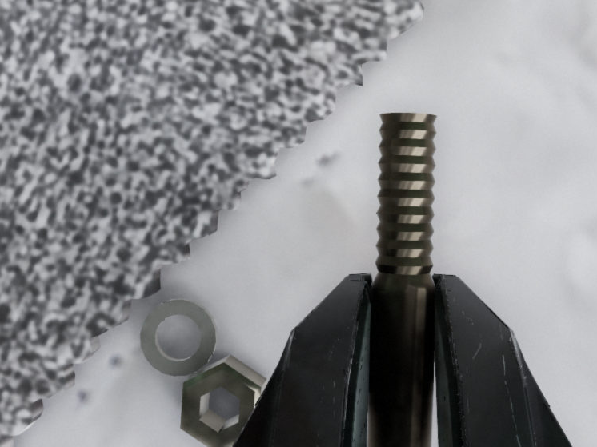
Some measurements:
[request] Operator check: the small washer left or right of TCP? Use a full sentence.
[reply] To reach the small washer, the hand has to go left.
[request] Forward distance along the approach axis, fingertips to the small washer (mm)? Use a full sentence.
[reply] The small washer lies ahead of the gripper tips, along the gripper axis, by 6 mm.
